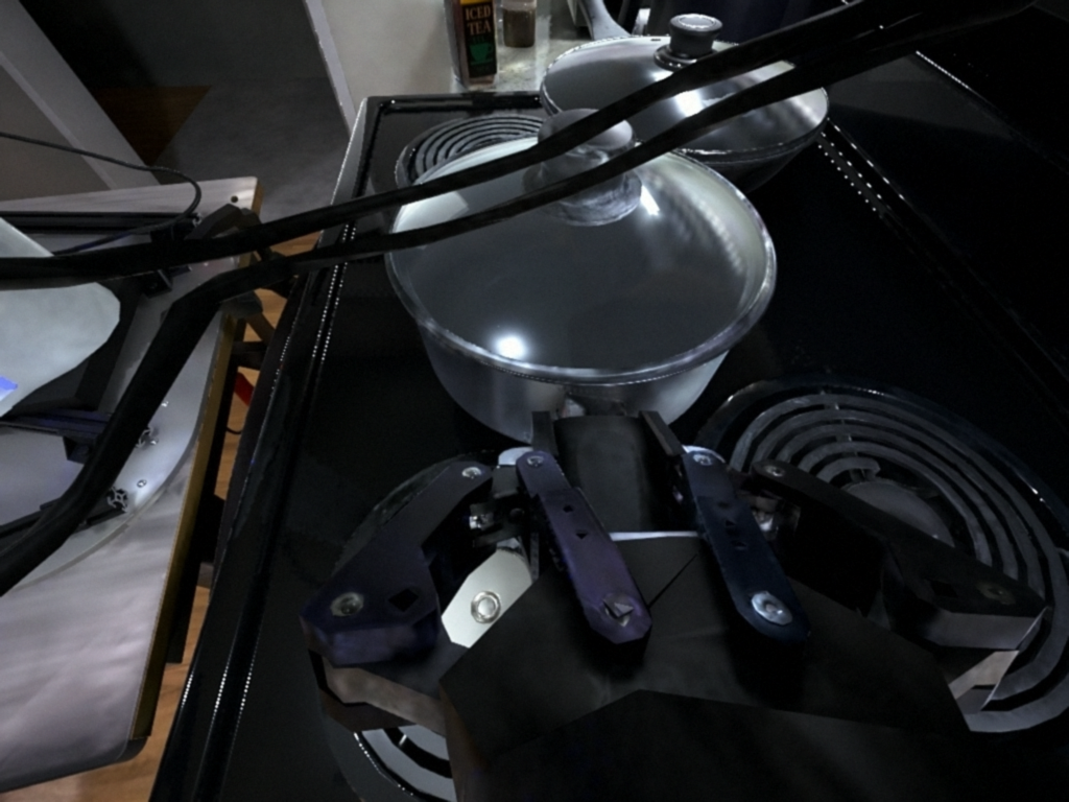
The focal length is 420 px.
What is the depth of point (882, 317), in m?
0.347
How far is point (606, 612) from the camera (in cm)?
7.1
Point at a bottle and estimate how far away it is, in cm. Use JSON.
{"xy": [518, 17], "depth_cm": 74.2}
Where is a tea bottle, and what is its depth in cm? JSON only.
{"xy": [466, 51], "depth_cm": 63.6}
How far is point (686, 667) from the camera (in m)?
0.069
